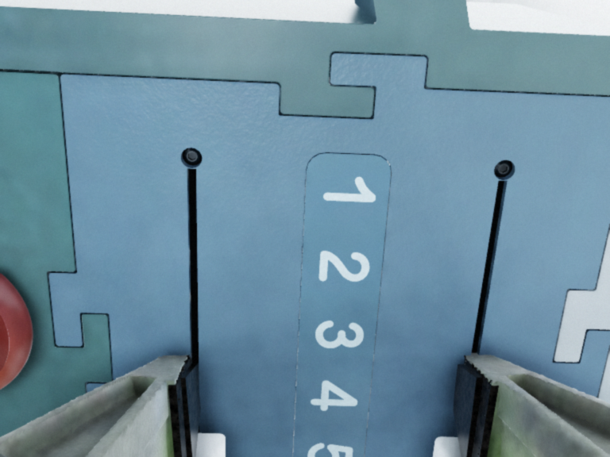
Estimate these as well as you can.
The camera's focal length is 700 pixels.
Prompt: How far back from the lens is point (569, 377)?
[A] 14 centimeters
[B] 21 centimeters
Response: A

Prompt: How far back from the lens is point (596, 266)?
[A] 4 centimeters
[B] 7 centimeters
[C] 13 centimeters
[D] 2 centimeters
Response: C

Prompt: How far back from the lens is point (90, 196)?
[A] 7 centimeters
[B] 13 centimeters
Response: B

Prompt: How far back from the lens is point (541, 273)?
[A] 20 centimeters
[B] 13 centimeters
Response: B

